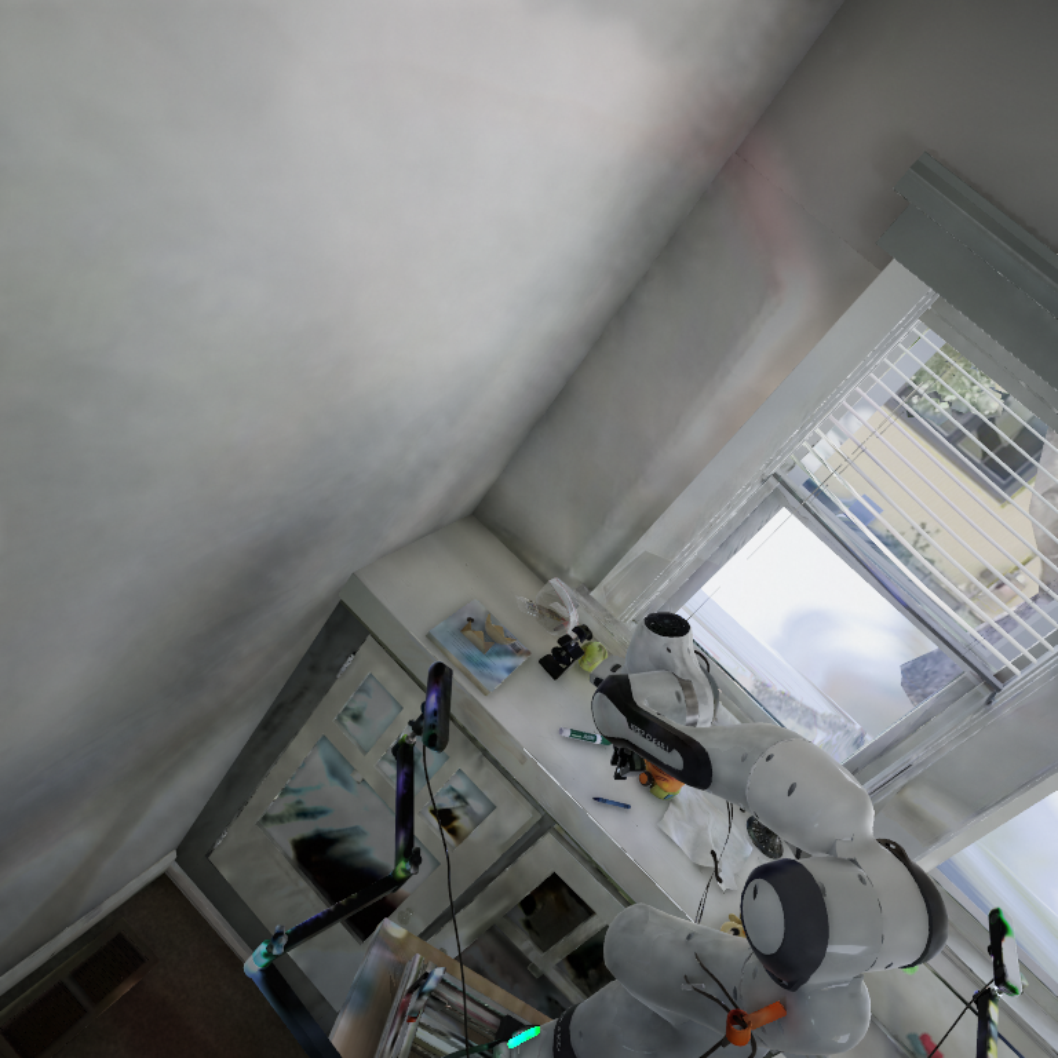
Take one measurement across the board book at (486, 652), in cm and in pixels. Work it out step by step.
True span: about 16.1 cm
Opposite edges: (449, 615), (509, 675)
Span in pixels = sqrt((509 - 449)^2 + (675 - 615)^2) = 85 px
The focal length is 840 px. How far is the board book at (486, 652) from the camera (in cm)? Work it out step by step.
Depth = focal length * true span / span in pixels = 840 * 16.1 / 85 = 159.1 cm
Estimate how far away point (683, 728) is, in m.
1.046
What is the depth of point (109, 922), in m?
1.911
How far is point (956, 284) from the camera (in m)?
1.401
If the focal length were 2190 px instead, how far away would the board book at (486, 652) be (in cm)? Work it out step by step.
Depth = focal length * true span / span in pixels = 2190 * 16.1 / 85 = 414.8 cm
